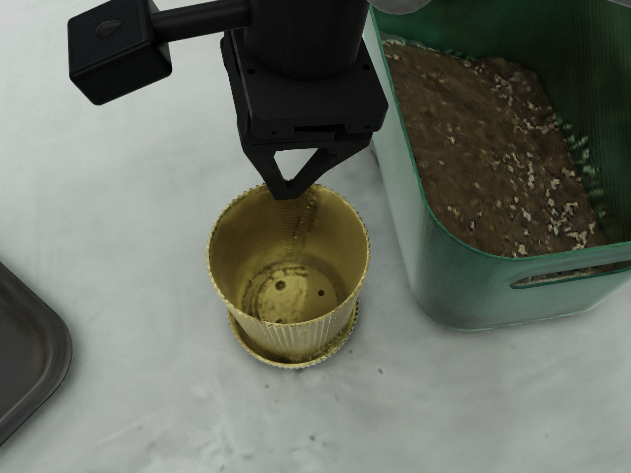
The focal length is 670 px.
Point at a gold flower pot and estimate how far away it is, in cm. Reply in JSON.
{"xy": [291, 268], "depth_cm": 48.5}
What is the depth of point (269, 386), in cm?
45.7
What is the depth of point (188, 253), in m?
0.504
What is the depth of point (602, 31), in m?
0.459
